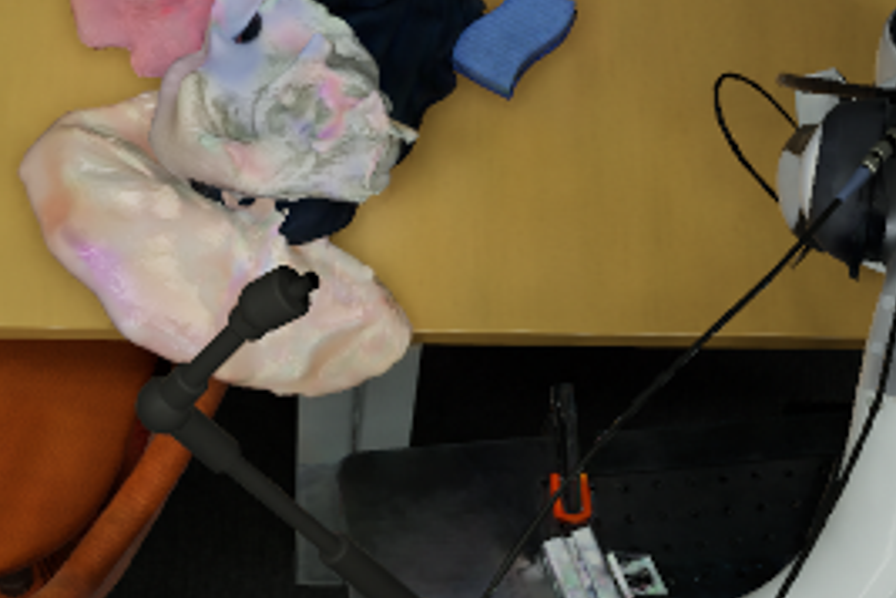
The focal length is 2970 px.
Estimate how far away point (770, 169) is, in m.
2.599
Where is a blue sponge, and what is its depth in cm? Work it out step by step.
Location: (525, 28)
Endpoints: (490, 13), (539, 59)
Span in the image = sqrt((539 - 490)^2 + (59 - 13)^2) = 67 px
Actual span: about 6.1 cm
Distance from the camera = focal length * actual span / span in the image = 2970 * 6.1 / 67 = 270.4 cm
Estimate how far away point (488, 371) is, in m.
3.323
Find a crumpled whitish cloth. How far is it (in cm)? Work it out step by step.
Location: (283, 125)
Endpoints: (231, 197), (345, 21)
Span in the image = sqrt((345 - 231)^2 + (197 - 21)^2) = 210 px
Actual span: about 18.1 cm
Distance from the camera = focal length * actual span / span in the image = 2970 * 18.1 / 210 = 256.0 cm
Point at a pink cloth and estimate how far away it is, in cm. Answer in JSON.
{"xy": [122, 11], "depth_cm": 267.8}
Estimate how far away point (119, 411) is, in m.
2.855
